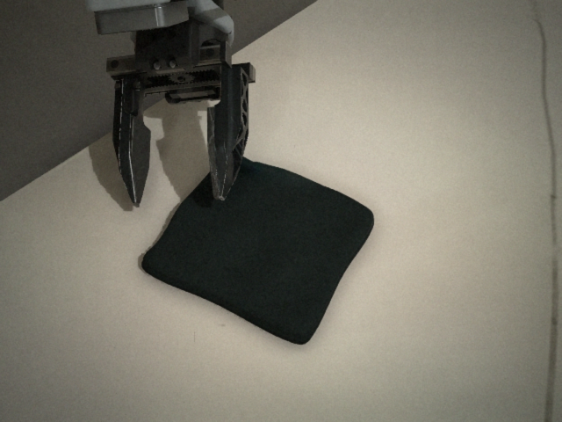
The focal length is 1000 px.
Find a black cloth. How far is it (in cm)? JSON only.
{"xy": [262, 268], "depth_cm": 56.3}
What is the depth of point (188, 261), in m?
0.562
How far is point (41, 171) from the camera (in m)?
1.724
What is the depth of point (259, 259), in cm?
56.9
